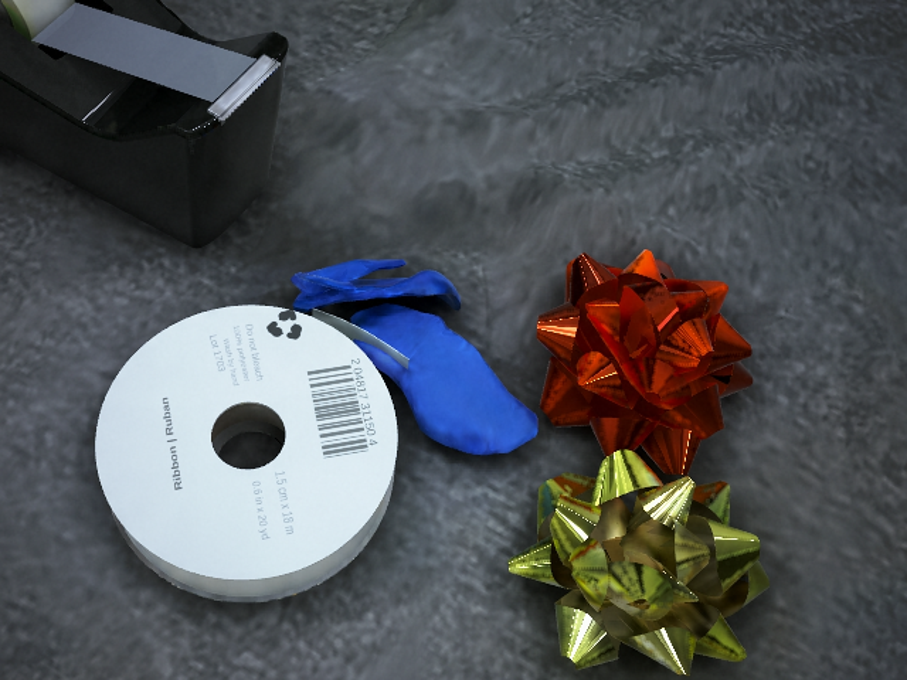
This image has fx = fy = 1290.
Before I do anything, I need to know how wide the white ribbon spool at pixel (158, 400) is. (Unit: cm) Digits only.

8.1

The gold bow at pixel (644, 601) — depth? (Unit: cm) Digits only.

35.4

